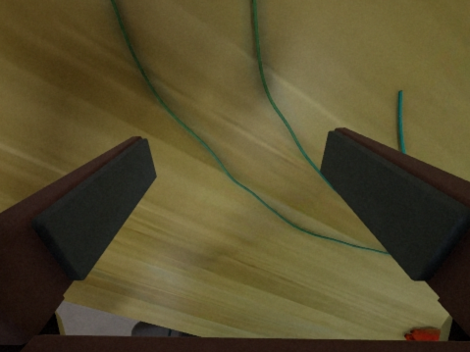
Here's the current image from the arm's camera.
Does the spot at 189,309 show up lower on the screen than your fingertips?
yes

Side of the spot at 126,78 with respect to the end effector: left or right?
left

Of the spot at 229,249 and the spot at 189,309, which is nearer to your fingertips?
spot at 229,249

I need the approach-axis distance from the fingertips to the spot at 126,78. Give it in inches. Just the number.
2.9

